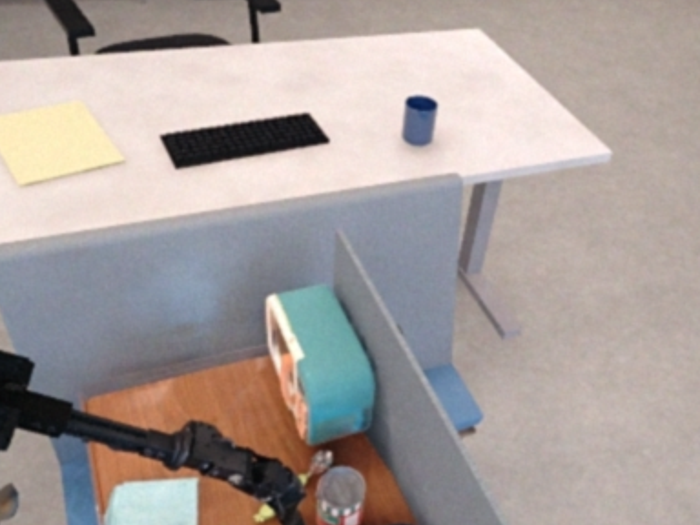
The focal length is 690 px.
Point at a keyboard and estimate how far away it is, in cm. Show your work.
Location: (277, 128)
Edges: (165, 152), (320, 126)
Span in the image = sqrt((320 - 165)**2 + (152 - 126)**2) = 157 px
True span ~ 35.8 cm
Distance = focal length * true span / span in the image = 690 * 35.8 / 157 = 157.3 cm
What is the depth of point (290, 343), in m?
1.01
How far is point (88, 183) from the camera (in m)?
1.41
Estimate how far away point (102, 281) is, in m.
1.07
